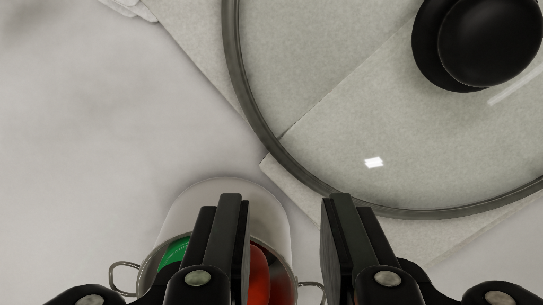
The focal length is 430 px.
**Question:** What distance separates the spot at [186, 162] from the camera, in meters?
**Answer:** roughly 0.281 meters

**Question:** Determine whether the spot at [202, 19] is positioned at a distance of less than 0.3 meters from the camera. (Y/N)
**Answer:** Y

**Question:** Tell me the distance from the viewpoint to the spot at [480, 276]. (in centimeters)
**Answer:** roughly 31.8 centimeters

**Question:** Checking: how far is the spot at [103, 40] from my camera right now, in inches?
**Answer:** roughly 9.8 inches

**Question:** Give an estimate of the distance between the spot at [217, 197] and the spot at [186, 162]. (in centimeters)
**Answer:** roughly 3.9 centimeters

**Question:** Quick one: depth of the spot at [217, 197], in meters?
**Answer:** roughly 0.257 meters

